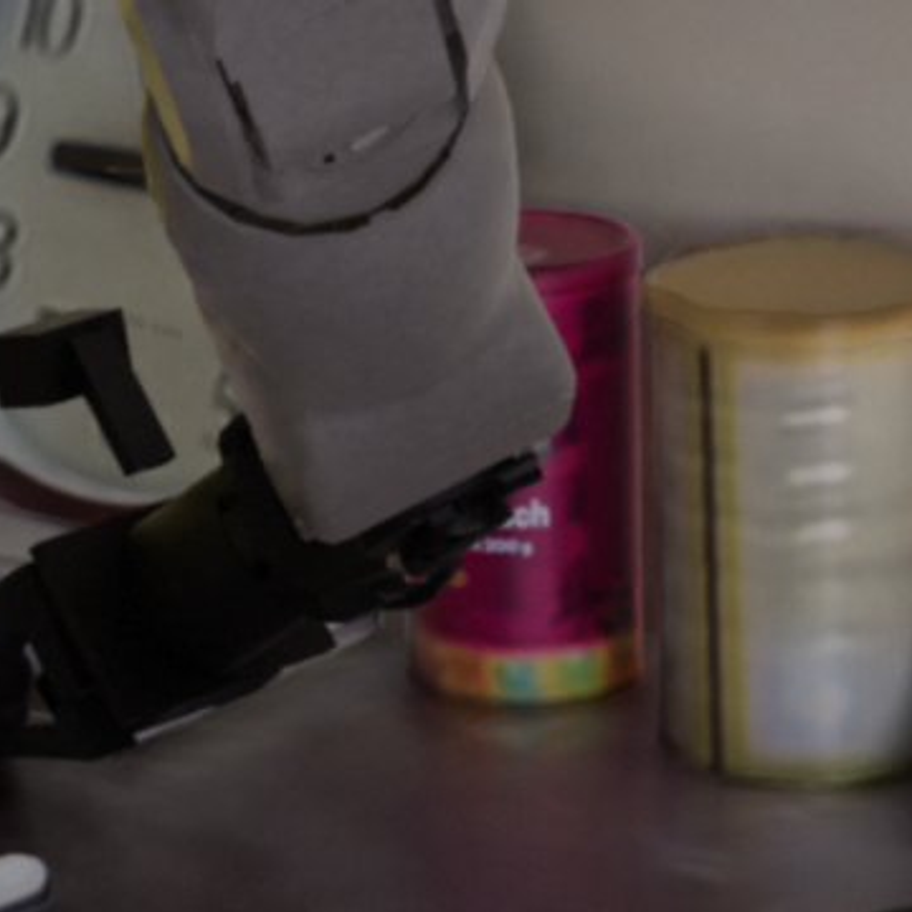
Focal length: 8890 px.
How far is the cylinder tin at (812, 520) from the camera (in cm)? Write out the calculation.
Real size ≈ 15.0 cm
Opposite edges: (810, 342), (816, 782)
Size in pixels = √((816 - 810)² + (782 - 342)²) = 440 px
Distance = focal length · real size / size in pixels = 8890 · 15.0 / 440 = 303.1 cm
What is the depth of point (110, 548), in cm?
288.1
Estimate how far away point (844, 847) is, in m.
2.872
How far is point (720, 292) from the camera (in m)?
2.919
